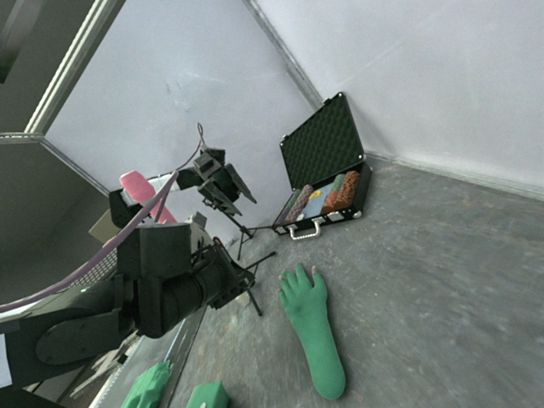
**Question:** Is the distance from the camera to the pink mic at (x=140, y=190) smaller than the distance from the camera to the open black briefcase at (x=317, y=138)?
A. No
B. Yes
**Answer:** B

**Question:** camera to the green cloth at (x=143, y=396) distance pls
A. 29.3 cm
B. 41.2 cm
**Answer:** B

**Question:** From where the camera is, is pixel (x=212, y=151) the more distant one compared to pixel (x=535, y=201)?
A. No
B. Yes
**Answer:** B

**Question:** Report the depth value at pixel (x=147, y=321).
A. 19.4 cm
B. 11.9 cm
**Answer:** A

